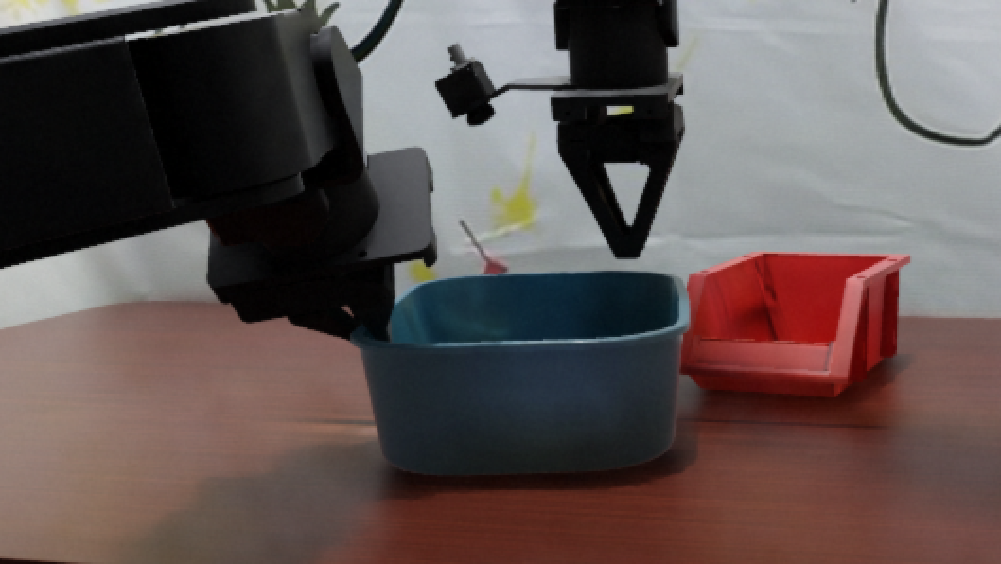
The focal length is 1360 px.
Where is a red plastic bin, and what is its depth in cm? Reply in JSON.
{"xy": [795, 305], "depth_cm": 92.4}
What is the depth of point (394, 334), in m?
0.732
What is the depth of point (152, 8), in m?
0.472
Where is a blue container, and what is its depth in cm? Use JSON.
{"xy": [600, 334], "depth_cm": 85.8}
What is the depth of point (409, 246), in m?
0.613
